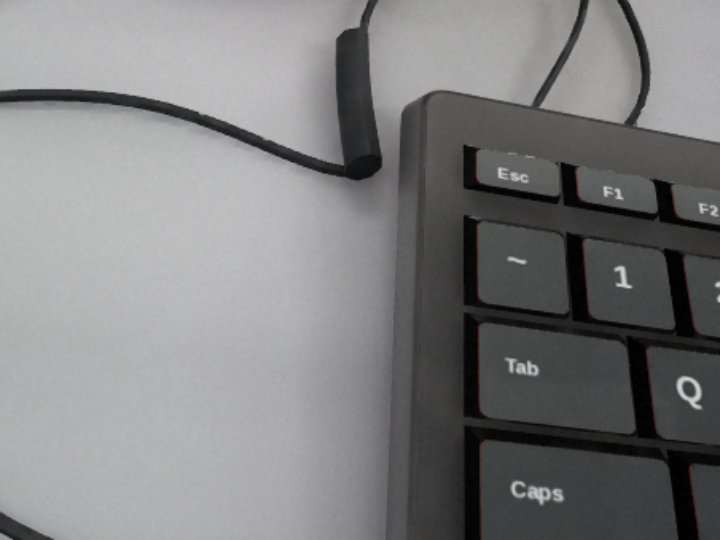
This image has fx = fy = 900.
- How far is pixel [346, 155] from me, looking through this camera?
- ~0.170 metres
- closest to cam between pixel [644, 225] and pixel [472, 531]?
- pixel [472, 531]
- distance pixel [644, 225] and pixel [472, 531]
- ~0.067 metres
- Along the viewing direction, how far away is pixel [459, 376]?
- ~0.134 metres
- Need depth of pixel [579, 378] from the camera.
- ~0.135 metres
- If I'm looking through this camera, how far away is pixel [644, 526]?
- ~0.125 metres
